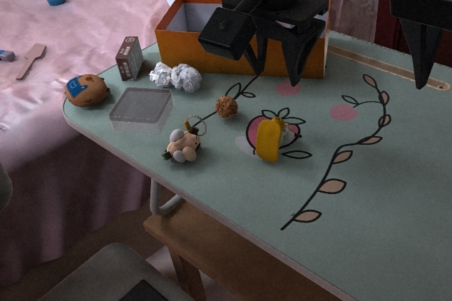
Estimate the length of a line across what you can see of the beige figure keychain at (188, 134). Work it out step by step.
Real span ≈ 6.1 cm
Edge pixels: (176, 163), (197, 115)
Apparent span = √((197 - 176)² + (163 - 115)²) = 52 px
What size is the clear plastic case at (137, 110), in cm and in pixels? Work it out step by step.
Real span ≈ 7.4 cm
Edge pixels: (112, 109), (171, 112)
Apparent span = √((171 - 112)² + (112 - 109)²) = 59 px
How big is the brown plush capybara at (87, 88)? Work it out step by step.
Real span ≈ 5.5 cm
Edge pixels: (69, 100), (104, 79)
Apparent span = √((104 - 69)² + (100 - 79)²) = 41 px
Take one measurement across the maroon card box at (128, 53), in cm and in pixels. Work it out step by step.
Real span ≈ 6.5 cm
Edge pixels: (124, 39), (135, 79)
Apparent span = √((135 - 124)² + (79 - 39)²) = 41 px
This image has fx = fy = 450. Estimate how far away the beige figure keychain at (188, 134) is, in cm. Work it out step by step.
Distance from the camera = focal length · real span / apparent span = 450 · 6.1 / 52 = 52.8 cm
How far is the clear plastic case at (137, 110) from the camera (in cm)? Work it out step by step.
Distance from the camera = focal length · real span / apparent span = 450 · 7.4 / 59 = 56.4 cm
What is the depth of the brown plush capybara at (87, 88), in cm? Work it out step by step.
Distance from the camera = focal length · real span / apparent span = 450 · 5.5 / 41 = 60.4 cm
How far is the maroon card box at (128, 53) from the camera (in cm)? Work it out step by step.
Distance from the camera = focal length · real span / apparent span = 450 · 6.5 / 41 = 71.3 cm
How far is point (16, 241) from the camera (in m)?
0.78
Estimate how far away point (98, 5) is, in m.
1.08
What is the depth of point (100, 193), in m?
0.86
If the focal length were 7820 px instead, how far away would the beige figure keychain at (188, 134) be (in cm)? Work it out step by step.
Distance from the camera = focal length · real span / apparent span = 7820 · 6.1 / 52 = 917.3 cm
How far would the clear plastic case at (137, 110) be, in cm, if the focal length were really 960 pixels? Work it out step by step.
Distance from the camera = focal length · real span / apparent span = 960 · 7.4 / 59 = 120.4 cm
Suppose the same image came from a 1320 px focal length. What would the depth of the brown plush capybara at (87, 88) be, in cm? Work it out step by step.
Distance from the camera = focal length · real span / apparent span = 1320 · 5.5 / 41 = 177.1 cm
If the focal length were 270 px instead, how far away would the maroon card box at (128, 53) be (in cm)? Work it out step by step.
Distance from the camera = focal length · real span / apparent span = 270 · 6.5 / 41 = 42.8 cm
